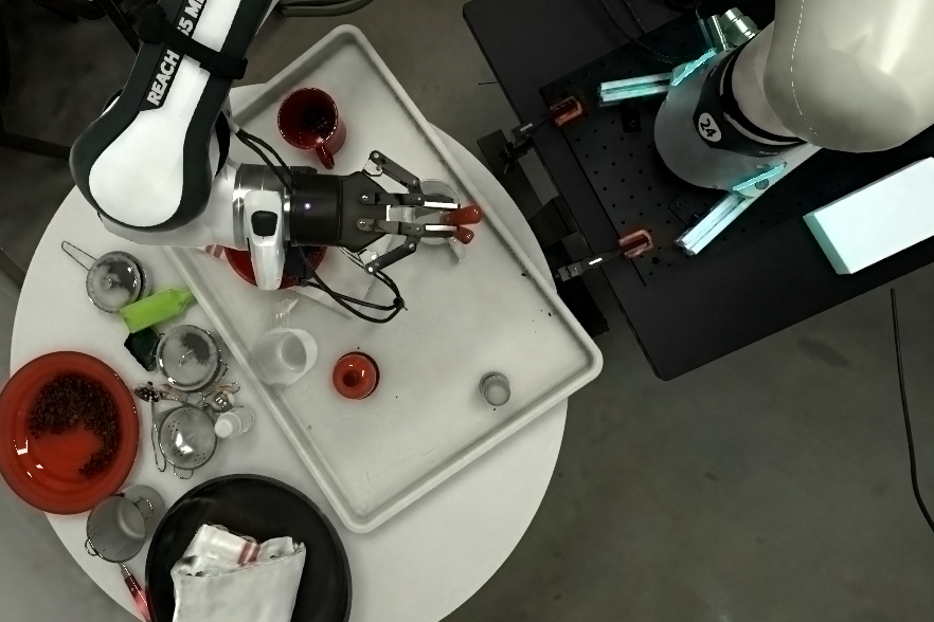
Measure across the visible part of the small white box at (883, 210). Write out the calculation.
Real span ≈ 8.8 cm
Edge pixels: (870, 183), (902, 249)
Span in pixels = sqrt((902 - 870)^2 + (249 - 183)^2) = 73 px
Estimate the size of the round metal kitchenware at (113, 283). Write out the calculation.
Real span ≈ 9.4 cm
Edge pixels: (113, 253), (113, 312)
Span in pixels = 312 - 253 = 59 px
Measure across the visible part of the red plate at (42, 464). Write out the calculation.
Real span ≈ 25.8 cm
Edge pixels: (65, 351), (65, 515)
Span in pixels = 515 - 351 = 164 px
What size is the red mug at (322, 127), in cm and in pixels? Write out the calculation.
Real span ≈ 11.0 cm
Edge pixels: (283, 101), (344, 143)
Span in pixels = sqrt((344 - 283)^2 + (143 - 101)^2) = 74 px
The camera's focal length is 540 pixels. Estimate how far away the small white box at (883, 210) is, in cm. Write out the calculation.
Depth = focal length * real span / span in pixels = 540 * 8.8 / 73 = 65.1 cm
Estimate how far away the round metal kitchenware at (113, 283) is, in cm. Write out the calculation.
Depth = focal length * real span / span in pixels = 540 * 9.4 / 59 = 86.0 cm
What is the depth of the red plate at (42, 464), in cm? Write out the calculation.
Depth = focal length * real span / span in pixels = 540 * 25.8 / 164 = 85.0 cm
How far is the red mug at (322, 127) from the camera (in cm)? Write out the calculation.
Depth = focal length * real span / span in pixels = 540 * 11.0 / 74 = 80.3 cm
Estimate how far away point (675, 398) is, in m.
1.44
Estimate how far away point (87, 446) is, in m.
0.88
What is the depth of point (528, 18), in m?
0.76
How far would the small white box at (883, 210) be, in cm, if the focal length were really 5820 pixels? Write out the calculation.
Depth = focal length * real span / span in pixels = 5820 * 8.8 / 73 = 701.6 cm
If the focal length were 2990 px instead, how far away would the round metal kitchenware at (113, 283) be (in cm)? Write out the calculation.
Depth = focal length * real span / span in pixels = 2990 * 9.4 / 59 = 476.4 cm
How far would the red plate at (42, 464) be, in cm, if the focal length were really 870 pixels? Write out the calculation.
Depth = focal length * real span / span in pixels = 870 * 25.8 / 164 = 136.9 cm
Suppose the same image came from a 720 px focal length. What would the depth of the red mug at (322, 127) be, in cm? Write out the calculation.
Depth = focal length * real span / span in pixels = 720 * 11.0 / 74 = 107.0 cm
